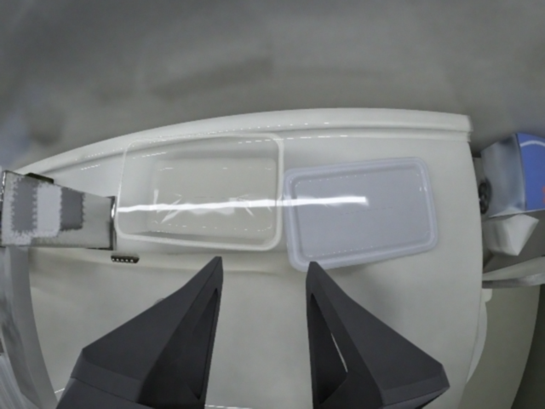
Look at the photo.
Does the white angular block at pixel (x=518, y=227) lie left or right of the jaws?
Right.
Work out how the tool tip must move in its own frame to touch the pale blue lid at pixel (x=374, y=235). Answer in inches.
Right 3.4 inches / down 1.3 inches / forward 2.7 inches.
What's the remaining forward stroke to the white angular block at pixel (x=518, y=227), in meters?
Approx. 0.095 meters.
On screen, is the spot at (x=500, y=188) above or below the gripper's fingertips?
Above.
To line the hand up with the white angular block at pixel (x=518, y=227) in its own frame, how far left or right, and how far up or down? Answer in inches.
Right 14.1 inches / down 2.3 inches.
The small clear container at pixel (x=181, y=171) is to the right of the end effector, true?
No.
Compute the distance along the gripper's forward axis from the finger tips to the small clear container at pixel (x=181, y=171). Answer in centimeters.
Approx. 11.8 centimeters.
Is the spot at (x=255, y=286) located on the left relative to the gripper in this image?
Yes.
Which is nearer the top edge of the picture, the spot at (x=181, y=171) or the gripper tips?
The spot at (x=181, y=171).
